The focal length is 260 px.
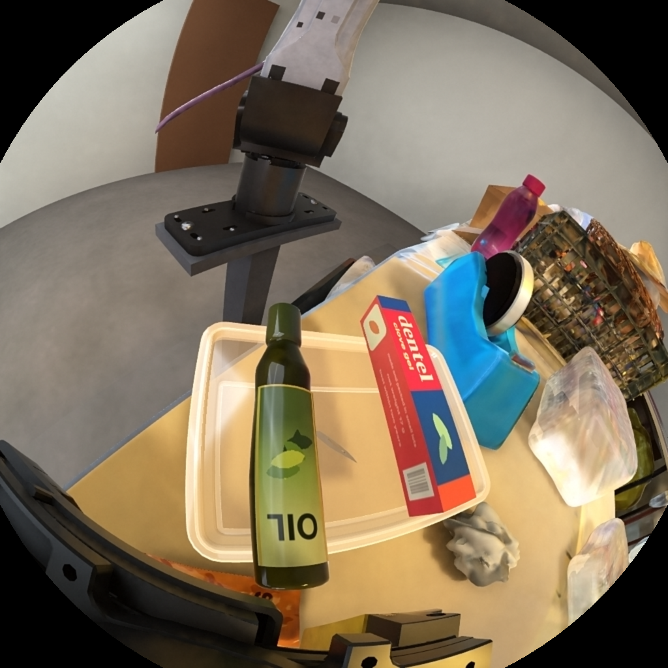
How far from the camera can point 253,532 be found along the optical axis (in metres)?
0.056

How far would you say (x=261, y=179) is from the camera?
0.634ft

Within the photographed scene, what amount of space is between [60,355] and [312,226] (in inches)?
43.07

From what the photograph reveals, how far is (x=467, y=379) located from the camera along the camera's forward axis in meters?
0.165

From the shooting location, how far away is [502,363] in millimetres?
149

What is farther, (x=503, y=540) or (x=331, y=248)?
(x=331, y=248)

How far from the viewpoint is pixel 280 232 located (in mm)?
243

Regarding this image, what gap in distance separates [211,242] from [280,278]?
45.82 inches

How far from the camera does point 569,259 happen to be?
27.5 centimetres

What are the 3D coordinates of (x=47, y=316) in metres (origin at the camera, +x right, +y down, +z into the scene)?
(-1.263, -0.076, 0.630)

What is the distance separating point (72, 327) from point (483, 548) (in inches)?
51.52

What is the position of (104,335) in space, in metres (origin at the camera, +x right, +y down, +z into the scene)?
(-0.901, 0.006, 0.734)

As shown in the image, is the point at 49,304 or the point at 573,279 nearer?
the point at 573,279

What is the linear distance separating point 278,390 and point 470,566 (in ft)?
0.490

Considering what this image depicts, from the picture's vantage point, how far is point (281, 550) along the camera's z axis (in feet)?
0.168

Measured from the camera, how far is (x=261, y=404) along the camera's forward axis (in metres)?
0.082

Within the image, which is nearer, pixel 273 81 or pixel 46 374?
pixel 273 81
